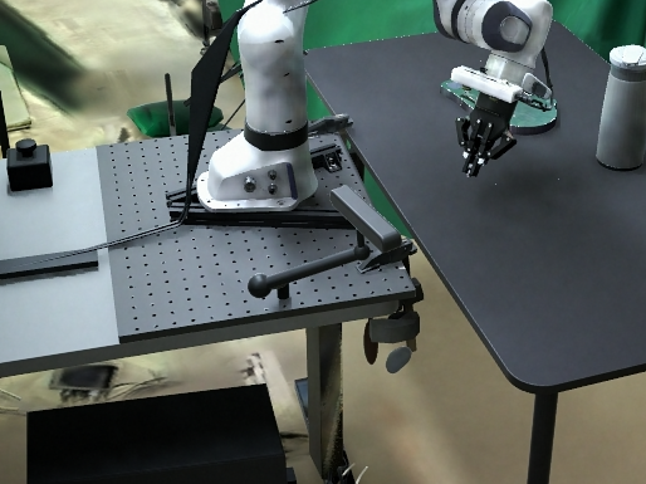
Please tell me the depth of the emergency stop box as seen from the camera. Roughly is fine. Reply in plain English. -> Roughly 2.3 meters.
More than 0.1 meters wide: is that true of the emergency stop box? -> No.
